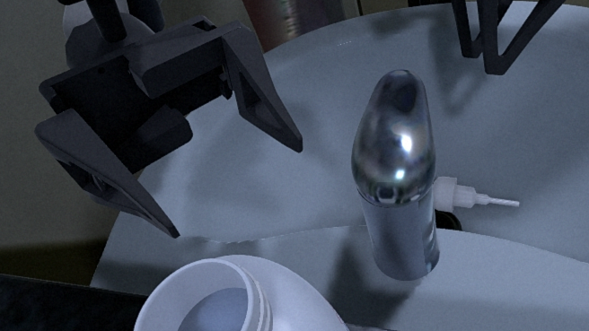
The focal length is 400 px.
Find the depth of the white pump at [444, 188].
Approximately 446 mm
please estimate depth for the chrome tap at [397, 243]
Approximately 249 mm
Is pixel [139, 239] or pixel [526, 305] the nearer one?
Pixel [526, 305]
Which has more distance from the camera: pixel [389, 226] or pixel [579, 187]?
Pixel [579, 187]
Calculate the distance from the white pump at [444, 188] to pixel [452, 178].
Approximately 18 mm
